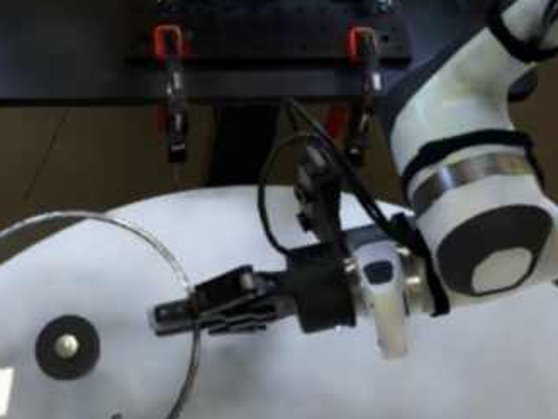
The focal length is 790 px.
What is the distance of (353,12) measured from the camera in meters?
0.855

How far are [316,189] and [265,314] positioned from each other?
0.115 m

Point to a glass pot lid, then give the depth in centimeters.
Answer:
(90, 401), 69.0 centimeters

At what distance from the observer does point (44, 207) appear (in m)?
1.601

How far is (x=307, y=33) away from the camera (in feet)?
2.735

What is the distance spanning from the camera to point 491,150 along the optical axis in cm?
60.5

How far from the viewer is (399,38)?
0.848m

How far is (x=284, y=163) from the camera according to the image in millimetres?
1734

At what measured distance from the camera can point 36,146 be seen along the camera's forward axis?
165.7 cm

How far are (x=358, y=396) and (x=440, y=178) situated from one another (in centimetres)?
27.9

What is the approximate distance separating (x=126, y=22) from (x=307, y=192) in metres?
0.278

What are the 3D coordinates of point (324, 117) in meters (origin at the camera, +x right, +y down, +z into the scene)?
(0.102, -0.208, 1.801)

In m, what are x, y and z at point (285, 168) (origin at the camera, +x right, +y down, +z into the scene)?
(0.013, -0.090, 1.729)

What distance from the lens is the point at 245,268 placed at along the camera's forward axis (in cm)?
65.0

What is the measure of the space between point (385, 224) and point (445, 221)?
0.199ft

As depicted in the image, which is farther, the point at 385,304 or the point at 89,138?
the point at 89,138

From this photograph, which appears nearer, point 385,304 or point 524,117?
point 385,304

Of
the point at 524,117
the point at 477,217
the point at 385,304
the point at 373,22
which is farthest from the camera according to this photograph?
the point at 524,117
